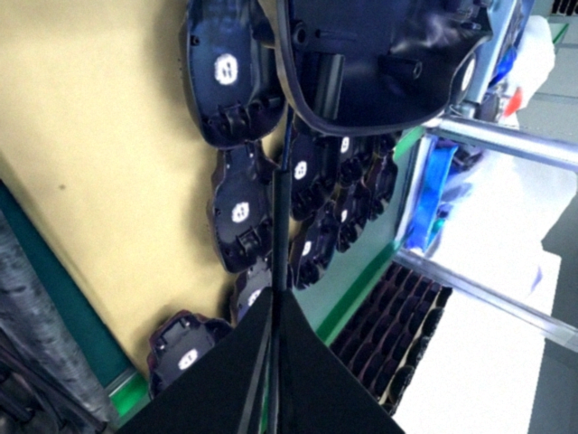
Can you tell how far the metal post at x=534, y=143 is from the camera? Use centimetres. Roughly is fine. 58 centimetres
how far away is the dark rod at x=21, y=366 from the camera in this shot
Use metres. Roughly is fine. 0.18 metres
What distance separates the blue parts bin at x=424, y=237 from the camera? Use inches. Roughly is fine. 38 inches
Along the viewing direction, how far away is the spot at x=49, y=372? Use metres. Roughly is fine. 0.20 metres
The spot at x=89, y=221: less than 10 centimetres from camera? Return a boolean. False
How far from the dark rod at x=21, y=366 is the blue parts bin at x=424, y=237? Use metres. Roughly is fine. 0.98 metres
